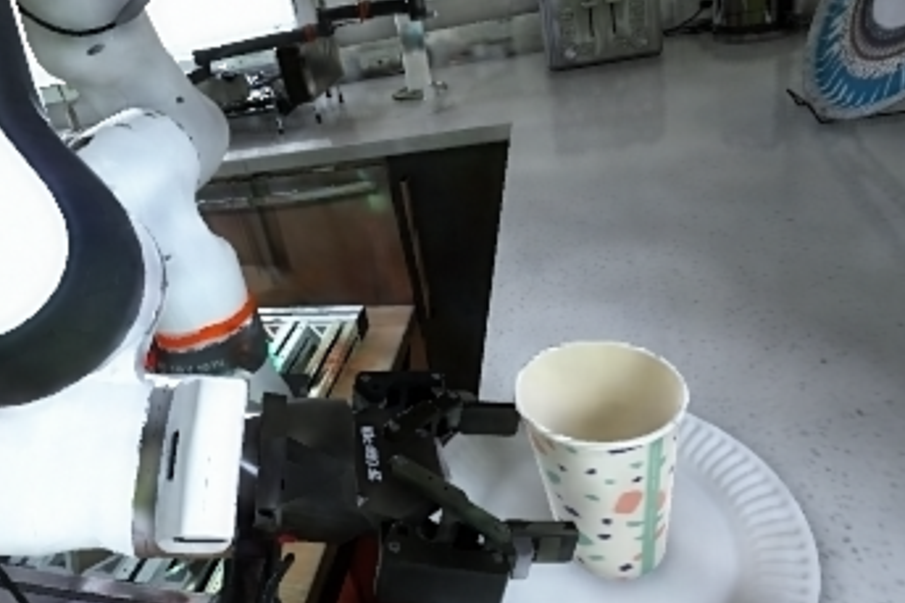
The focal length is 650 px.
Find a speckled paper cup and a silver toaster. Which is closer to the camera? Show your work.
Speckled paper cup: at (622, 391), depth ≈ 39.1 cm
Silver toaster: at (580, 19), depth ≈ 145.2 cm
Compare the depths: 39.1 < 145.2
Answer: speckled paper cup
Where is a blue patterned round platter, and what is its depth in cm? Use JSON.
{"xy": [874, 19], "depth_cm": 91.0}
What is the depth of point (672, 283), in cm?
63.1
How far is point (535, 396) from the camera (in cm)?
38.9
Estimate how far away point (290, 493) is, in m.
0.316
